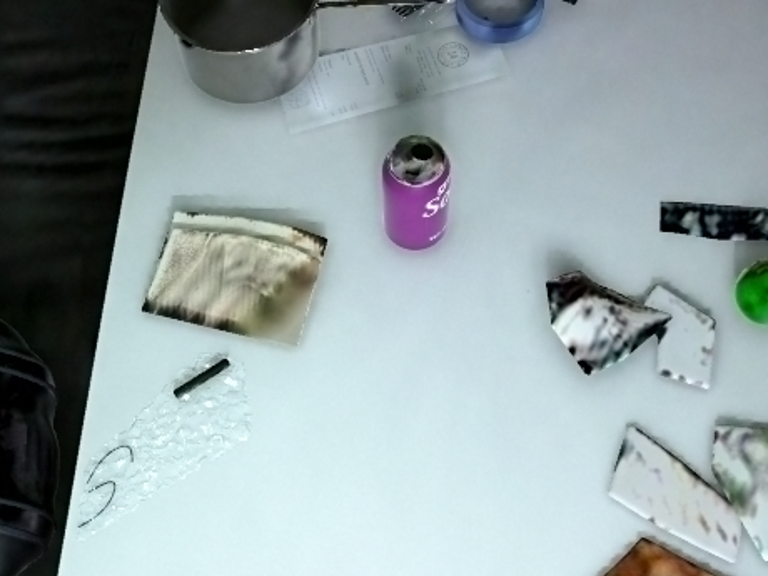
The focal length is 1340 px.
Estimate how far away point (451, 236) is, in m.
1.362
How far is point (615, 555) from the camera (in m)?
1.210
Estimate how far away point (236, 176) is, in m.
1.421
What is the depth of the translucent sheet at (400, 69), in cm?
145.6
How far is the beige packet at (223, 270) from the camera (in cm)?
140.0
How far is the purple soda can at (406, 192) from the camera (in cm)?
128.1
